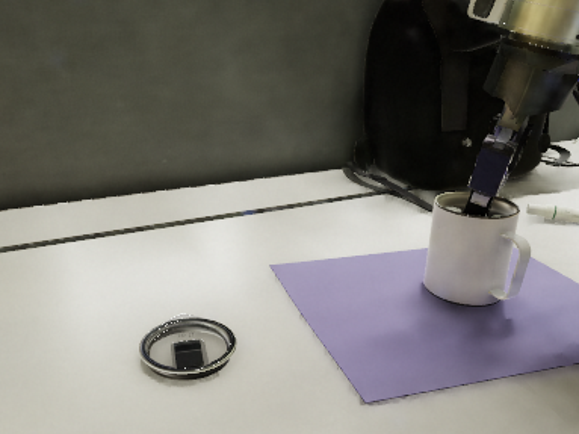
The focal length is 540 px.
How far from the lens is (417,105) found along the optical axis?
37.33 inches

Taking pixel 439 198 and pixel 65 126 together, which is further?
pixel 65 126

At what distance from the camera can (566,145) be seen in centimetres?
136.0

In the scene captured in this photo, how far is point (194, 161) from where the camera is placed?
0.953 m

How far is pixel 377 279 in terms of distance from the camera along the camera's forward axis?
62.6 cm

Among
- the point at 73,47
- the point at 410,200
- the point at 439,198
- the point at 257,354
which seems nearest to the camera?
the point at 257,354

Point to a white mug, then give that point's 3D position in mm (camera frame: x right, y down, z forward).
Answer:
[460,277], at (174, 63, 563)

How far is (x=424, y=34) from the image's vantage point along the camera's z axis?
93.0 centimetres

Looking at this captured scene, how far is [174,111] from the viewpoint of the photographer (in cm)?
90.9

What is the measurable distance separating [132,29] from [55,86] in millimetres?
147

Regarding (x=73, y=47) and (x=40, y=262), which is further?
(x=73, y=47)

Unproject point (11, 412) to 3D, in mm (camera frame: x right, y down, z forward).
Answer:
(-210, 147, 398)

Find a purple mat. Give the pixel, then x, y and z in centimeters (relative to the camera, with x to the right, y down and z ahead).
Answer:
(378, 331), at (8.4, 11.0, 51.9)

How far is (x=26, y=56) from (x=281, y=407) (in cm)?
64.7

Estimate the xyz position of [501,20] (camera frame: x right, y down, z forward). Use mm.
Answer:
(186, -173, 492)

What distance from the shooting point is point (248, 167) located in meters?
1.008

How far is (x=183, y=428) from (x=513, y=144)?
357 mm

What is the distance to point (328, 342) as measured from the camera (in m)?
0.498

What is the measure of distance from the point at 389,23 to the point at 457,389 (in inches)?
28.26
